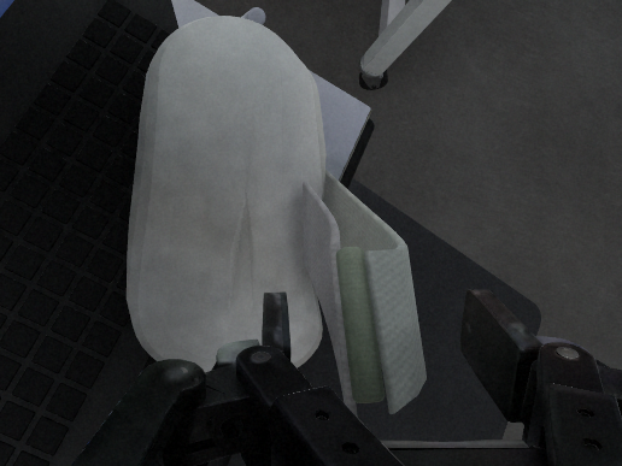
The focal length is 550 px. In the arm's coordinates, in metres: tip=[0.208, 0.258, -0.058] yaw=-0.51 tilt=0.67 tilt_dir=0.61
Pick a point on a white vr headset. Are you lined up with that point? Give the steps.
White vr headset: pixel (227, 239)
Spot straight below the gripper: (340, 323)
Offset right in the picture ≈ -0.026 m
Offset up in the picture ≈ 0.045 m
Picture right, in the arm's axes = (cos(yaw), sin(yaw)) = (cos(-0.51), sin(-0.51)) = (0.873, -0.488)
Picture up, in the arm's axes = (-sin(yaw), cos(yaw)) = (0.488, 0.873)
Move = offset right × picture right + offset up × picture up = -0.026 × (0.873, -0.488) + 0.045 × (0.488, 0.873) = (-0.001, 0.052) m
Goal = tip + move = (0.208, 0.258) + (-0.001, 0.052) = (0.207, 0.310) m
Distance to move = √((-0.001)² + 0.052²) = 0.052 m
Lined up (within 0.02 m)? 0.052 ≥ 0.02, so no
